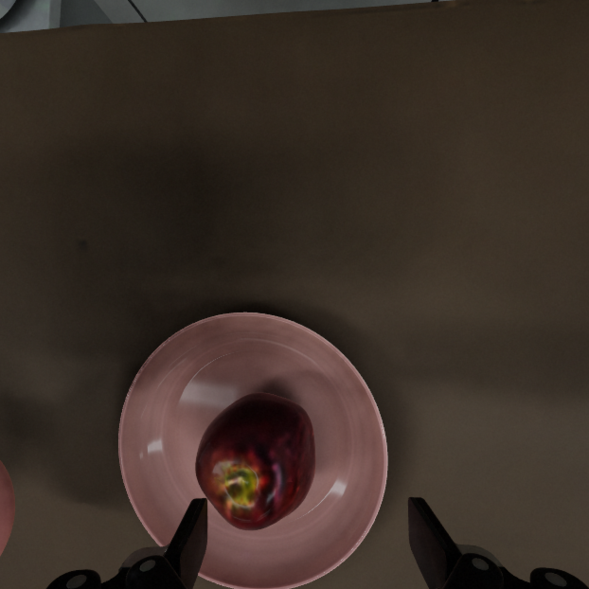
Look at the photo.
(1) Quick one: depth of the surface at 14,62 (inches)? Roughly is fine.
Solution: 12
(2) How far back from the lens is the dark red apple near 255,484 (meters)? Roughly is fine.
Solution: 0.18
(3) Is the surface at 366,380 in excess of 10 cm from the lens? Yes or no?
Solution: yes
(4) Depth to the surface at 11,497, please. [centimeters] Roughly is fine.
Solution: 22
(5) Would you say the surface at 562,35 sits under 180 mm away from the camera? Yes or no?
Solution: no
